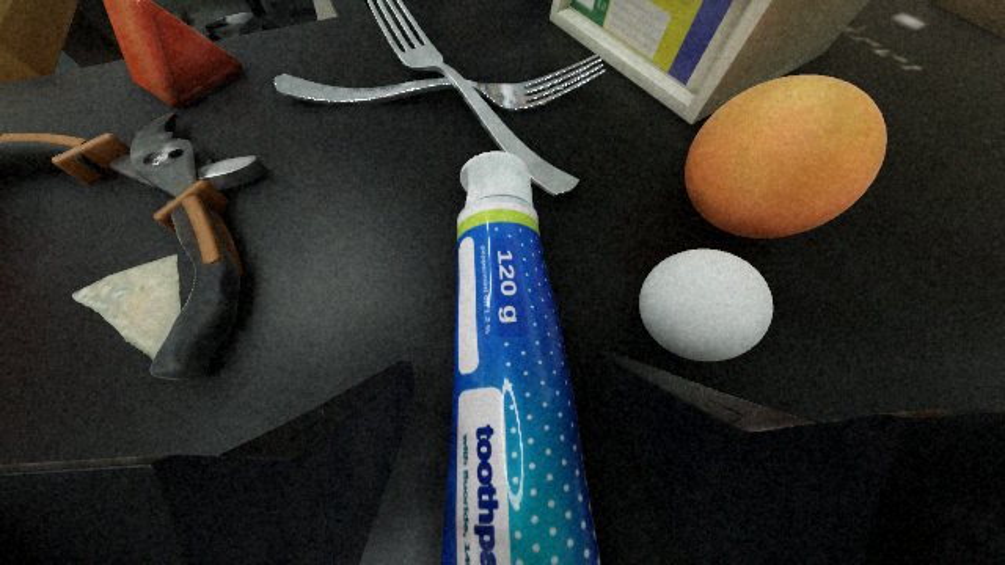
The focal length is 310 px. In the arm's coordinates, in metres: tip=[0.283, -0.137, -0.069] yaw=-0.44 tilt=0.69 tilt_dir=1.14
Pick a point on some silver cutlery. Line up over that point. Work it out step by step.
Silver cutlery: at (286, 83)
Going straight down, the gripper lands at: (505, 377)
Error right in the picture ≈ -0.117 m
Error up in the picture ≈ 0.168 m
Picture right, in the arm's axes = (cos(yaw), sin(yaw)) = (cos(-0.44), sin(-0.44)) = (0.905, -0.426)
Picture up, in the arm's axes = (-sin(yaw), cos(yaw)) = (0.426, 0.905)
Move = error right × picture right + error up × picture up = -0.117 × (0.905, -0.426) + 0.168 × (0.426, 0.905) = (-0.034, 0.202) m
Goal = tip + move = (0.283, -0.137) + (-0.034, 0.202) = (0.249, 0.065) m
Length of the move = √((-0.034)² + 0.202²) = 0.205 m
Lined up to begin with (within 0.02 m)? 0.205 ≥ 0.02, so no
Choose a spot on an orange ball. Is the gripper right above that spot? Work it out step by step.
Orange ball: at (778, 176)
Going straight down, the gripper lands at: (505, 377)
Error right in the picture ≈ 0.097 m
Error up in the picture ≈ 0.055 m
Picture right, in the arm's axes = (cos(yaw), sin(yaw)) = (cos(-0.44), sin(-0.44)) = (0.905, -0.426)
Picture up, in the arm's axes = (-sin(yaw), cos(yaw)) = (0.426, 0.905)
Move = error right × picture right + error up × picture up = 0.097 × (0.905, -0.426) + 0.055 × (0.426, 0.905) = (0.111, 0.008) m
Goal = tip + move = (0.283, -0.137) + (0.111, 0.008) = (0.394, -0.129) m
Length of the move = √(0.111² + 0.008²) = 0.111 m
Lined up (within 0.02 m)? 0.111 ≥ 0.02, so no
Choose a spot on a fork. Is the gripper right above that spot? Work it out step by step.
Fork: at (415, 55)
Going straight down, the gripper lands at: (505, 377)
Error right in the picture ≈ -0.045 m
Error up in the picture ≈ 0.197 m
Picture right, in the arm's axes = (cos(yaw), sin(yaw)) = (cos(-0.44), sin(-0.44)) = (0.905, -0.426)
Picture up, in the arm's axes = (-sin(yaw), cos(yaw)) = (0.426, 0.905)
Move = error right × picture right + error up × picture up = -0.045 × (0.905, -0.426) + 0.197 × (0.426, 0.905) = (0.043, 0.197) m
Goal = tip + move = (0.283, -0.137) + (0.043, 0.197) = (0.326, 0.060) m
Length of the move = √(0.043² + 0.197²) = 0.202 m
Lined up (within 0.02 m)? 0.202 ≥ 0.02, so no
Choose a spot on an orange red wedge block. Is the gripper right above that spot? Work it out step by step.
Orange red wedge block: at (182, 80)
Going straight down, the gripper lands at: (505, 377)
Error right in the picture ≈ -0.171 m
Error up in the picture ≈ 0.169 m
Picture right, in the arm's axes = (cos(yaw), sin(yaw)) = (cos(-0.44), sin(-0.44)) = (0.905, -0.426)
Picture up, in the arm's axes = (-sin(yaw), cos(yaw)) = (0.426, 0.905)
Move = error right × picture right + error up × picture up = -0.171 × (0.905, -0.426) + 0.169 × (0.426, 0.905) = (-0.083, 0.226) m
Goal = tip + move = (0.283, -0.137) + (-0.083, 0.226) = (0.200, 0.089) m
Length of the move = √((-0.083)² + 0.226²) = 0.241 m
Lined up (within 0.02 m)? 0.241 ≥ 0.02, so no
